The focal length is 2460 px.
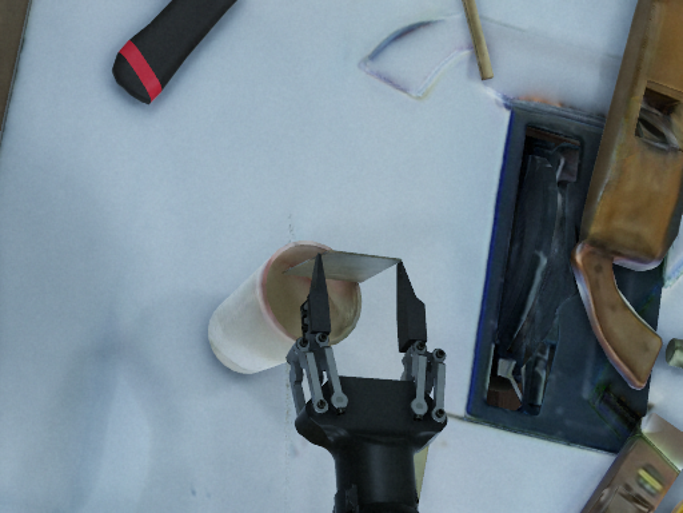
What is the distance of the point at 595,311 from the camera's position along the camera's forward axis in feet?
6.084

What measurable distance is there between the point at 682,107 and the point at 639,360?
20.1 centimetres

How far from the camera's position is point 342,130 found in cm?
184.2

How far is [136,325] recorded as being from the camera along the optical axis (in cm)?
175.5

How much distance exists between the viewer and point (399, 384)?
1539 millimetres

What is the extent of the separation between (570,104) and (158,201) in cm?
34.3

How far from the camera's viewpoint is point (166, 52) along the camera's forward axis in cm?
179.0

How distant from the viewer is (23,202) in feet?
5.746

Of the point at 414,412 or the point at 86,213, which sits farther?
the point at 86,213

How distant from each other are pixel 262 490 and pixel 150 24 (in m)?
0.348

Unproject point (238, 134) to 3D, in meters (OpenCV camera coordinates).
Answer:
(-0.076, -0.090, 1.816)

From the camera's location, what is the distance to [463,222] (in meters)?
1.855

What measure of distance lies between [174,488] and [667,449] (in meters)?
0.374

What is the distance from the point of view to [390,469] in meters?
1.494

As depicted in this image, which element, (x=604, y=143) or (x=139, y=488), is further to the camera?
(x=604, y=143)

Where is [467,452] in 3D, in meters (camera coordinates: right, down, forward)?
(0.093, 0.144, 1.809)

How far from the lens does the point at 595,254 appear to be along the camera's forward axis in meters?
1.867

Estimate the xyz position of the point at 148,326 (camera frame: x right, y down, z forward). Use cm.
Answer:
(-13.7, 5.0, 175.7)

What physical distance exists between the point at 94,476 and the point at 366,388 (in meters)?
0.275

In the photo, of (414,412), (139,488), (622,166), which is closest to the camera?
(414,412)

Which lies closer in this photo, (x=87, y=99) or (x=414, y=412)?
(x=414, y=412)

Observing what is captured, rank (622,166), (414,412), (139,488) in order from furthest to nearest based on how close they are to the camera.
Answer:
(622,166), (139,488), (414,412)

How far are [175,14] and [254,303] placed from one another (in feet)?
0.836
